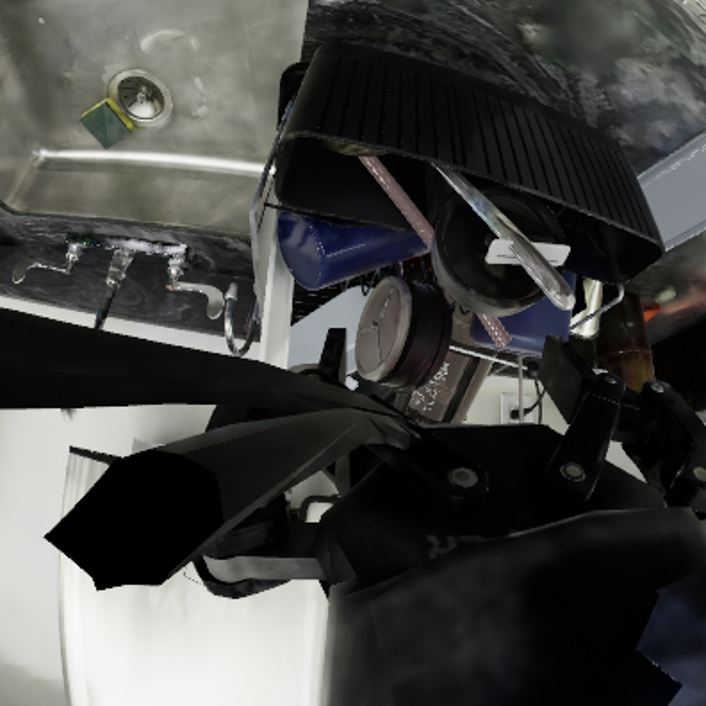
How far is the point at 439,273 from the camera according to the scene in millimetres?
208

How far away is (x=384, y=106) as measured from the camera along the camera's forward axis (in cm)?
18.5

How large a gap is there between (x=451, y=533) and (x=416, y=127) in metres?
0.194

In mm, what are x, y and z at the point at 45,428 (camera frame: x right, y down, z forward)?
(-519, 137, 510)

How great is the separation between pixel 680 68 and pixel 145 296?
0.770 m

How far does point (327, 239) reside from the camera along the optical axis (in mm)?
230

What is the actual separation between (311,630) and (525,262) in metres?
0.388

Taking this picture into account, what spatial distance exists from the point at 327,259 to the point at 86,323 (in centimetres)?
57.0

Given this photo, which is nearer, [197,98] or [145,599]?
[145,599]

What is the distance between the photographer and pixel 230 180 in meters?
0.560

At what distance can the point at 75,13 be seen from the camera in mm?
270

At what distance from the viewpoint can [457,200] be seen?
0.646 ft

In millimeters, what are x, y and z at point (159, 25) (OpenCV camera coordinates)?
(-247, -396, 318)

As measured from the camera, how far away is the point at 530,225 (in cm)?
20.0

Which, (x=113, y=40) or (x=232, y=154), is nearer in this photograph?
(x=113, y=40)

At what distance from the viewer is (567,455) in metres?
0.077

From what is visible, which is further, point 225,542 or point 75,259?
point 75,259
